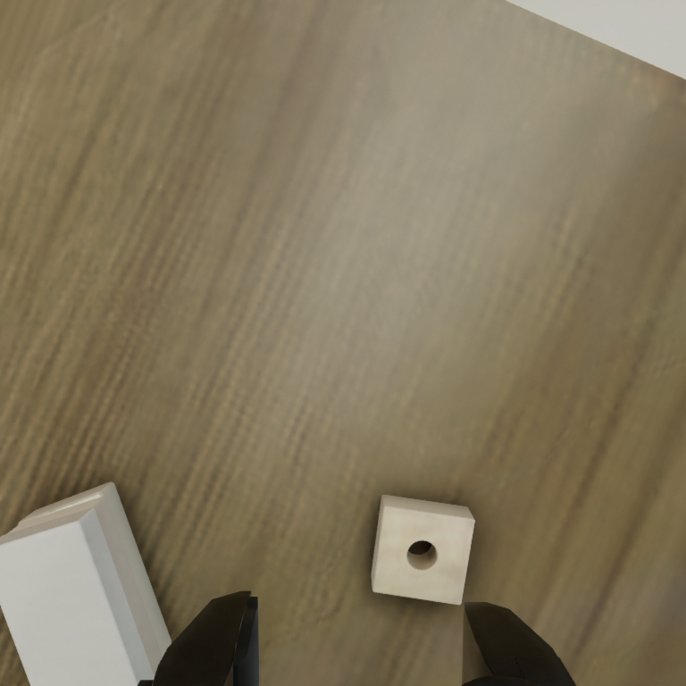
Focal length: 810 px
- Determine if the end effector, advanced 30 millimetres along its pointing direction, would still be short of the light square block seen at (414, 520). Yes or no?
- yes
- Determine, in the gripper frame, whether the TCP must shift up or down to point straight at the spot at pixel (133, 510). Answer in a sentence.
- Shift up.
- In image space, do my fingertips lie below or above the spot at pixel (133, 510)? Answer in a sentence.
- The fingertips appear below the spot at pixel (133, 510) in the picture.
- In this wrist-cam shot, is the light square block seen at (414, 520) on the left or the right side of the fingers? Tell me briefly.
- Confirmed: right.
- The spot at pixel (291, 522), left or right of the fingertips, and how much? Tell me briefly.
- Maybe 22 millimetres to the left.
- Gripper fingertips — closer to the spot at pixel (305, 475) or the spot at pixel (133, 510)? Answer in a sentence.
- Closer one's the spot at pixel (305, 475).
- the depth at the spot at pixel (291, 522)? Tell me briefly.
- Looks like 278 millimetres.
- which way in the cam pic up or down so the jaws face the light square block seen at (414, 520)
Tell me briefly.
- Up, as the camera sees it.
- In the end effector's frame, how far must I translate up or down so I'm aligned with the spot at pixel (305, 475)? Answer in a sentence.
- You'd move 25 millimetres up.
